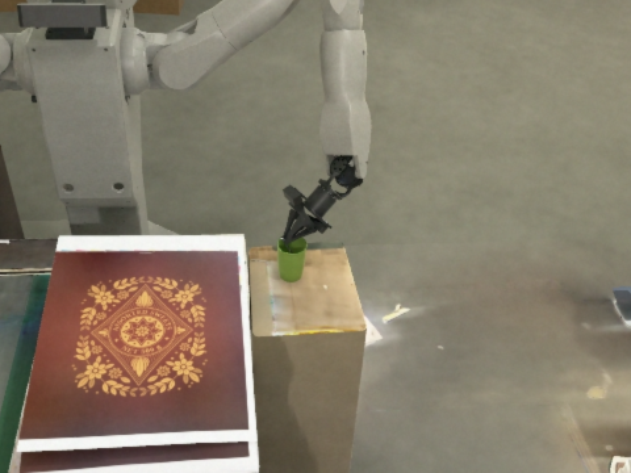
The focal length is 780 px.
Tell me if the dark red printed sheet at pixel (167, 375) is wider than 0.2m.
yes
